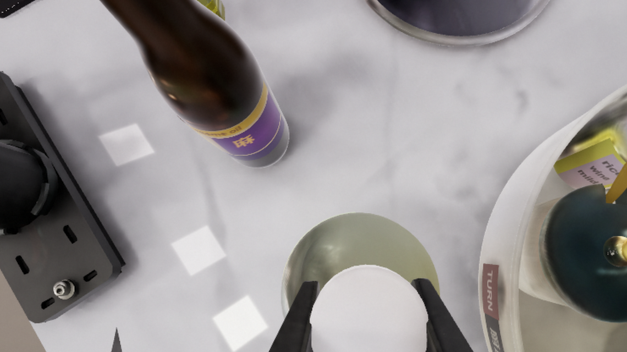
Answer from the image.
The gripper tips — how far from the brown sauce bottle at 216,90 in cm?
Approximately 11.8 cm.
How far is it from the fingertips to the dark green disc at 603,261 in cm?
Roughly 14.6 cm.
